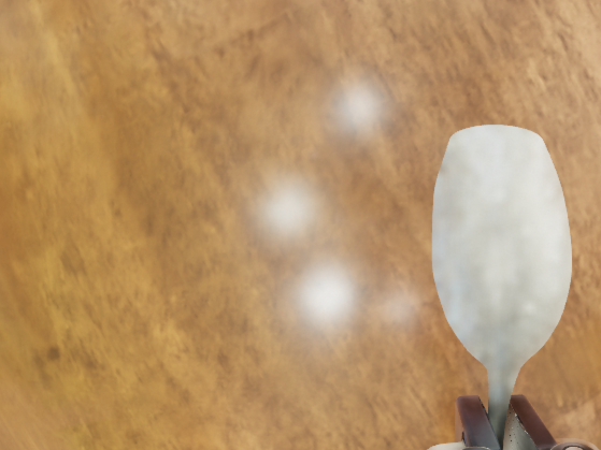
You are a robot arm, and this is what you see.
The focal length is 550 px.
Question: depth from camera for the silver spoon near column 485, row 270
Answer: roughly 128 mm

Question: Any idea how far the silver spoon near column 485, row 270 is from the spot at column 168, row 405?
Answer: roughly 155 mm

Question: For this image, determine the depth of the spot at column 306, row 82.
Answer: roughly 206 mm

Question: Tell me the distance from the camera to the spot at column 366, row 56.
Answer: roughly 201 mm

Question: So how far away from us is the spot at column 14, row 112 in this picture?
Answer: roughly 227 mm

